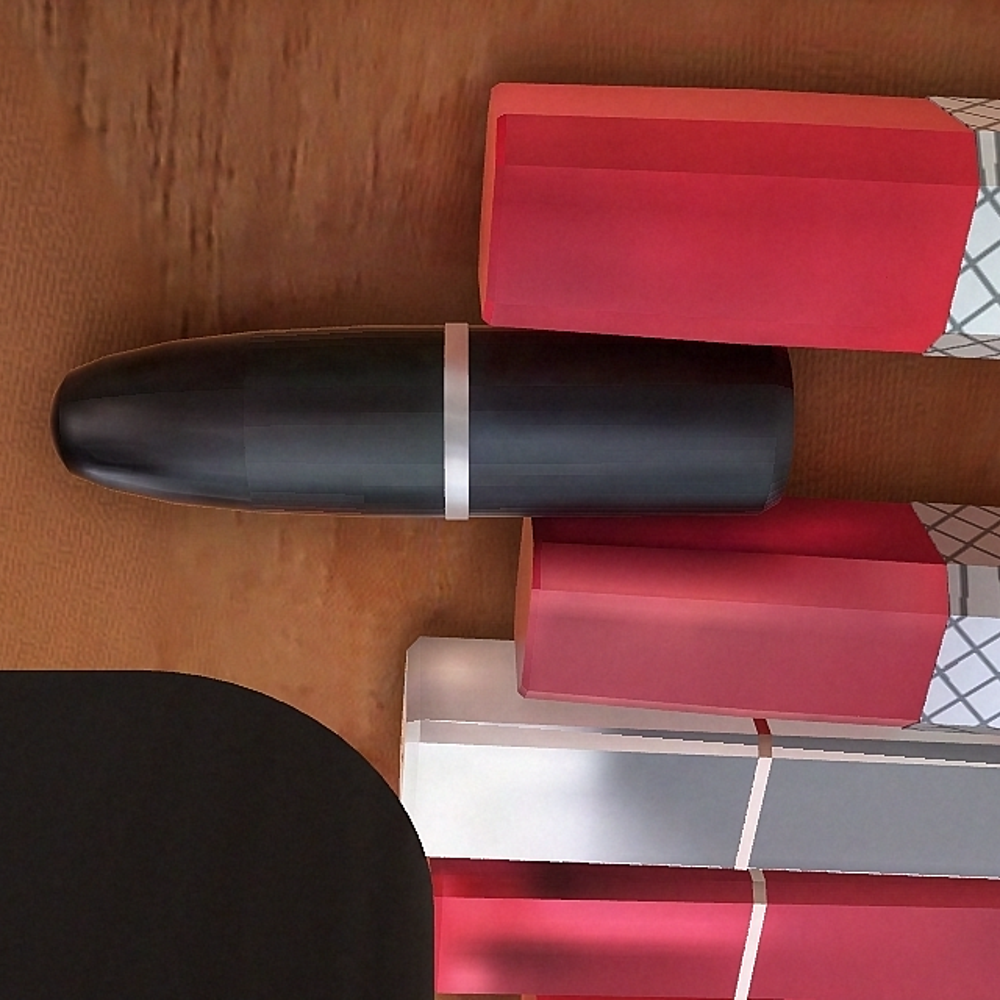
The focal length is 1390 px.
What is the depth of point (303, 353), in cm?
14.1
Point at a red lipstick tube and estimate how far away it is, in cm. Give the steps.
Location: (658, 238)
Edge pixels: (481, 202), (898, 224)
Apparent size = √((898 - 481)² + (224 - 202)²) = 418 px
Physical size ≈ 3.8 cm
Distance = focal length × physical size / apparent size = 1390 × 3.8 / 418 = 12.6 cm
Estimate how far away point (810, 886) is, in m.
0.17
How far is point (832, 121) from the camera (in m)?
0.13
